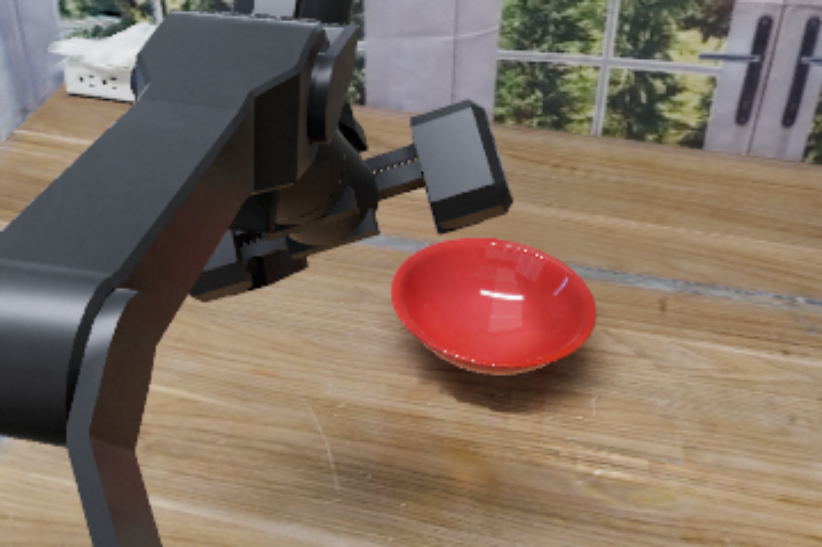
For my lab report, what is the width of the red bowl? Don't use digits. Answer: one hundred sixty-one millimetres
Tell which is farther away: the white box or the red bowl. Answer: the white box
